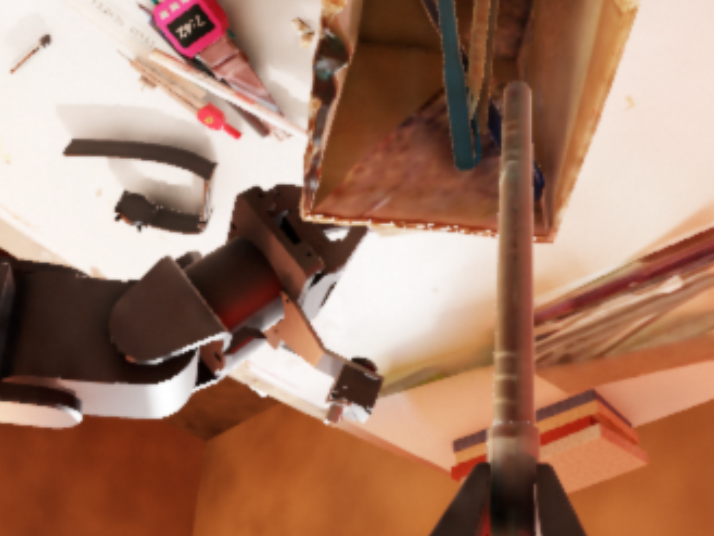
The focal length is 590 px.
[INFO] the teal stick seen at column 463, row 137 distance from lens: 265mm
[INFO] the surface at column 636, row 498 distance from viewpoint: 1016mm
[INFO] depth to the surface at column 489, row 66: 274mm
